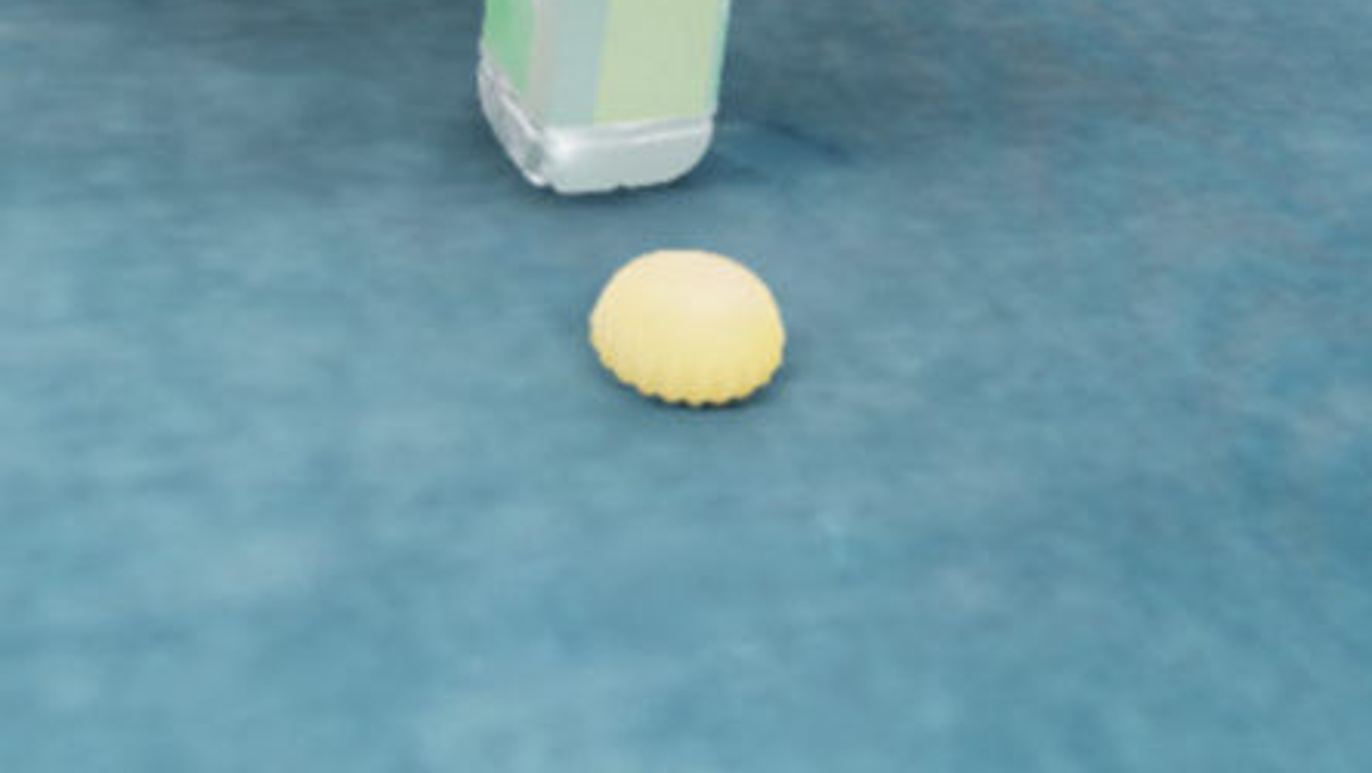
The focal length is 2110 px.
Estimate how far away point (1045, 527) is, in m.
0.47
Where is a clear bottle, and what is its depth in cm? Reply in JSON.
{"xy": [597, 44], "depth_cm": 54.1}
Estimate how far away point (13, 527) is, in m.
0.44
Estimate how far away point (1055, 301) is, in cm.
55.3
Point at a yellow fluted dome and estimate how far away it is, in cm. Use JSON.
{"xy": [678, 347], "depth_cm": 49.0}
